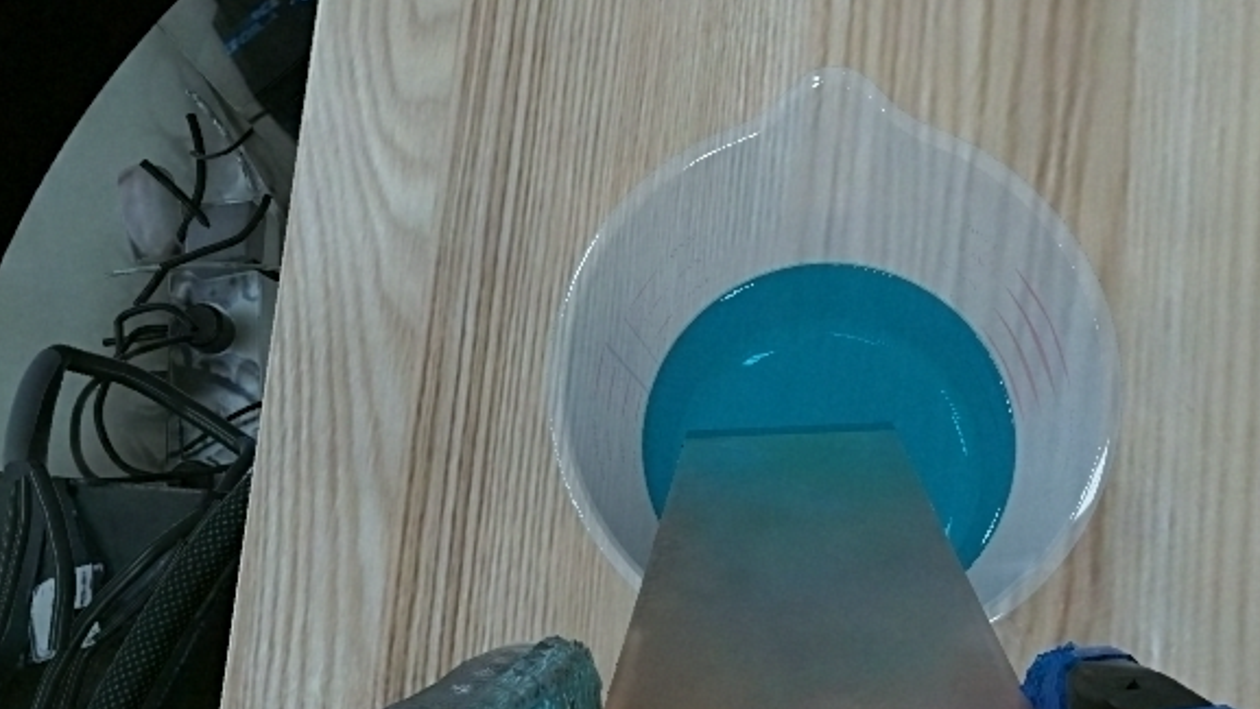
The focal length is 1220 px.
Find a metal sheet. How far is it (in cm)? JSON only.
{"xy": [811, 633], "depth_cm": 14.5}
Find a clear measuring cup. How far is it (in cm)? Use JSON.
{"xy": [1009, 395], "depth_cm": 25.3}
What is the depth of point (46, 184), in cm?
108.7
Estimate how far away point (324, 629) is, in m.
0.28
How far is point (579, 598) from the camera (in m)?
0.28
